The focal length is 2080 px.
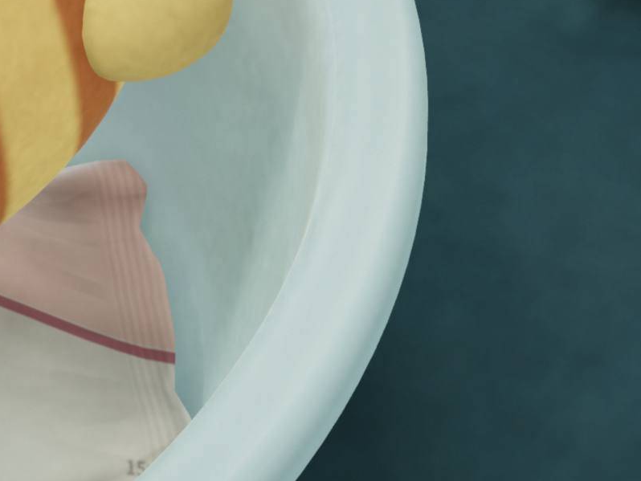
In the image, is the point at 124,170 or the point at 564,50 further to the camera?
the point at 564,50

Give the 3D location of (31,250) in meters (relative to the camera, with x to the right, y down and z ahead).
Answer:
(-0.052, 0.002, 0.376)

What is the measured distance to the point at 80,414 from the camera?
356 millimetres

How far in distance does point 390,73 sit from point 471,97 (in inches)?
5.12

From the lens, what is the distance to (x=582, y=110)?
0.443m

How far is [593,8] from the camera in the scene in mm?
462

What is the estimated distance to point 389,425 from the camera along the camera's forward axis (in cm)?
39.3

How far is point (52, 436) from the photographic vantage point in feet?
1.157

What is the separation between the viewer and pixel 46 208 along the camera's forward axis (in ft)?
1.291

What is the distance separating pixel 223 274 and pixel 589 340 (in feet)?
0.249

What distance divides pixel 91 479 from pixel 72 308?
3.4 centimetres

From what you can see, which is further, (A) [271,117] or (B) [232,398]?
(A) [271,117]

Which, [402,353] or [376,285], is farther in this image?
[402,353]

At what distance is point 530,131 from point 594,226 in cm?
2.8

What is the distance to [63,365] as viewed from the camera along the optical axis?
35.9 centimetres

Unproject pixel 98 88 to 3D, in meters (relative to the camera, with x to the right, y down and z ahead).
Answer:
(-0.034, -0.023, 0.316)

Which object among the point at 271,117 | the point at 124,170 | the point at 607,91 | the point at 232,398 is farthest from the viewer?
the point at 607,91

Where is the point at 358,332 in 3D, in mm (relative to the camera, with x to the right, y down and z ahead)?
(5, 13, 288)

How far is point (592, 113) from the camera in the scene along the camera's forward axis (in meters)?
0.442

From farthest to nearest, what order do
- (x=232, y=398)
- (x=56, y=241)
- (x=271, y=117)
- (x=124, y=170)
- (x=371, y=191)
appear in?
1. (x=124, y=170)
2. (x=56, y=241)
3. (x=271, y=117)
4. (x=371, y=191)
5. (x=232, y=398)

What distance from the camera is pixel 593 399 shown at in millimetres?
396
